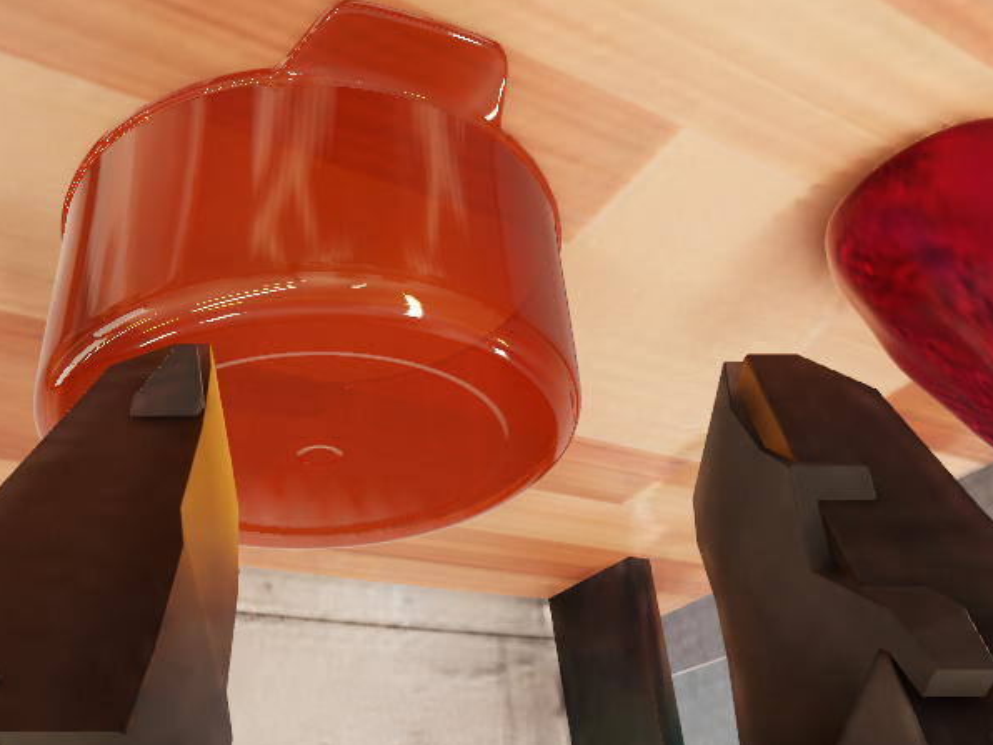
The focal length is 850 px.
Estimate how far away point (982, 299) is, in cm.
12.5
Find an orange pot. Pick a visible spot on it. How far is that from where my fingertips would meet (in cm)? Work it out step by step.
Where the fingertips would meet: at (472, 442), depth ≈ 9.1 cm
Orange pot: at (197, 217), depth ≈ 10.3 cm
Forward = object depth − fingertip depth = 10.3 − 9.1 = 1.2 cm
Right of the fingertips ≈ -3.3 cm
Down from the fingertips ≈ -2.5 cm
Straight-line distance = √(forward² + right² + down²) = √(1.2² + (-3.3)² + (-2.5)²) = 4.3 cm
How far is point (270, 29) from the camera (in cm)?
11.2
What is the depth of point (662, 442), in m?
0.22
